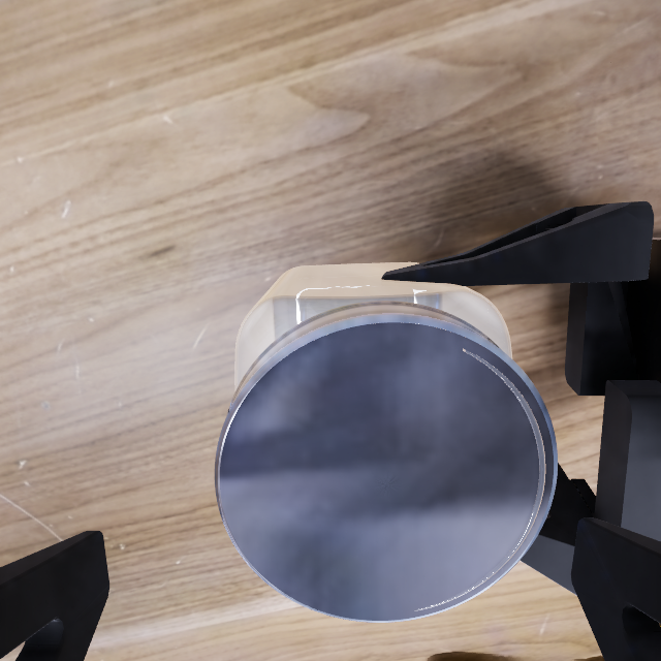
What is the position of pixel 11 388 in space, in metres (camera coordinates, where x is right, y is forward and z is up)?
(-0.171, 0.245, -0.031)

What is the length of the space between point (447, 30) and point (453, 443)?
18.8 cm

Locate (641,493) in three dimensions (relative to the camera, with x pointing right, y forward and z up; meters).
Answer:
(0.095, 0.139, -0.049)

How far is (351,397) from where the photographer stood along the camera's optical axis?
0.106 metres

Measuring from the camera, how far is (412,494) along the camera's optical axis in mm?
112

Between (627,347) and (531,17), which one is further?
(531,17)

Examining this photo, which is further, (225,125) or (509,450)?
(225,125)

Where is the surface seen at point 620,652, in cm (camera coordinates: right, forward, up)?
(4.6, 7.3, -5.1)

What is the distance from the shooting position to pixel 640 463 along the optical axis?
0.136 meters

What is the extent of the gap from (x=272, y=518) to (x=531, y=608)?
247mm

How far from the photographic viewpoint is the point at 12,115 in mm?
213

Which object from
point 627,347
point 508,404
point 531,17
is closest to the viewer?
point 508,404

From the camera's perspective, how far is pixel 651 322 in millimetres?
165

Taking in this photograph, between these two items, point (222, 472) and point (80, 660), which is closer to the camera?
point (80, 660)

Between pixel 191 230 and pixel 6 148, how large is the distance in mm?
93

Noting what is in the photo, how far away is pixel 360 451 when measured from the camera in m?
0.109

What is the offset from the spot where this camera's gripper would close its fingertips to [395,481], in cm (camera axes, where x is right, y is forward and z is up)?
(1.4, 2.4, 0.6)

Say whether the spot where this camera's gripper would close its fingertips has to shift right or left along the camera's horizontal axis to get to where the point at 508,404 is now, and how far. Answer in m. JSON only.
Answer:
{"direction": "right", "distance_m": 0.040}

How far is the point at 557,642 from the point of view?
0.284 meters

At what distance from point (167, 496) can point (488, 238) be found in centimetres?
22.4

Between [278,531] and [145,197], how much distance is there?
0.175 m

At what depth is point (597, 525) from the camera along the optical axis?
79 millimetres

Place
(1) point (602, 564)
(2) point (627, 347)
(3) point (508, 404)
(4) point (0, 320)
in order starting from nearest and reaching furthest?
(1) point (602, 564), (3) point (508, 404), (2) point (627, 347), (4) point (0, 320)

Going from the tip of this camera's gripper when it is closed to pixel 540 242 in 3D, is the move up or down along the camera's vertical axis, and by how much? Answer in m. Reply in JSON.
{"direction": "up", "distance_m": 0.068}

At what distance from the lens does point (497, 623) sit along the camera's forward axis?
280 mm

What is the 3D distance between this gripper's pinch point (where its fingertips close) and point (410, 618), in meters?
0.052

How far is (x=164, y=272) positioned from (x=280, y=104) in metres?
0.098
